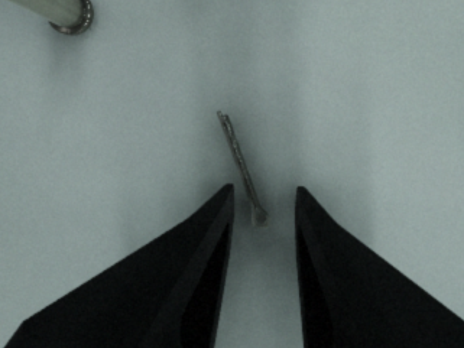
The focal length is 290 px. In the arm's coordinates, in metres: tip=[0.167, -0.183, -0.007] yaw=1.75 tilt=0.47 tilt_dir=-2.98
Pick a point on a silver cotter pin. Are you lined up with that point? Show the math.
Silver cotter pin: pixel (239, 155)
Going straight down, the gripper lands at: (265, 193)
Offset right in the image ≈ -0.011 m
Offset up in the image ≈ 0.016 m
Image right, in the arm's axes = (cos(yaw), sin(yaw)) = (cos(1.75), sin(1.75)) = (-0.178, 0.984)
Image up, in the arm's axes = (-sin(yaw), cos(yaw)) = (-0.984, -0.178)
Move = offset right × image right + offset up × image up = -0.011 × (-0.178, 0.984) + 0.016 × (-0.984, -0.178) = (-0.014, -0.014) m
New position = tip + move = (0.167, -0.183) + (-0.014, -0.014) = (0.153, -0.197) m
Distance to move = √((-0.014)² + (-0.014)²) = 0.01980 m
Lined up (within 0.02 m)? 0.01980 < 0.02, so yes
